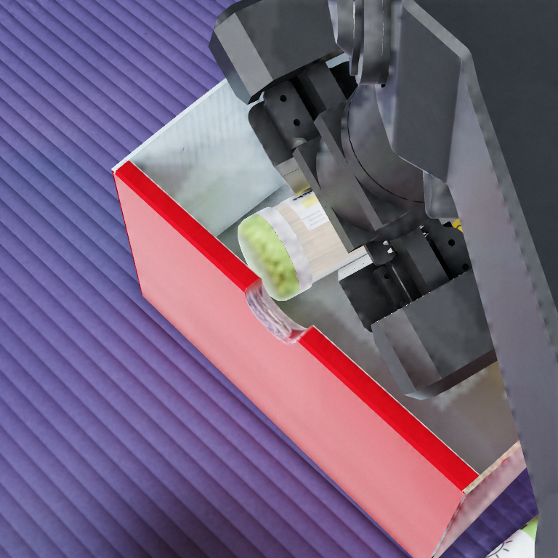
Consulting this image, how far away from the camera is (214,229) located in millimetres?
557

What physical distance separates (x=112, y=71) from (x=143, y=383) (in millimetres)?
203

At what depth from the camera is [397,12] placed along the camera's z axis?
26.9 cm

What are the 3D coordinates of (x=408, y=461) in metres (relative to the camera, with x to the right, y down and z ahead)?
(0.050, 0.070, 0.407)

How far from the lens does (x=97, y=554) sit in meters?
0.480

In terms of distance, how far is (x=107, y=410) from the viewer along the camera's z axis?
51.5cm

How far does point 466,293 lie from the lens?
1.455 ft

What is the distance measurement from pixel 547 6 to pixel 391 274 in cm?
21.8

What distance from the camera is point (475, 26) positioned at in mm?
251

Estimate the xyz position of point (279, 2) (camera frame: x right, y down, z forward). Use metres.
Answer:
(0.000, -0.117, 0.452)

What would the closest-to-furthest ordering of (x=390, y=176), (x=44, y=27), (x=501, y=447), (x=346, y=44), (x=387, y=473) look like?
(x=346, y=44) < (x=390, y=176) < (x=387, y=473) < (x=501, y=447) < (x=44, y=27)

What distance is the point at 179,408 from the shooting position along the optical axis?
0.516 metres

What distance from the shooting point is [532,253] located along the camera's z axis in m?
0.195

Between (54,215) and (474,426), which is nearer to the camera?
(474,426)

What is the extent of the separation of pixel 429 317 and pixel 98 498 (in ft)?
0.584

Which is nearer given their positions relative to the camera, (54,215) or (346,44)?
(346,44)

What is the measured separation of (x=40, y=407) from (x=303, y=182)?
168 mm
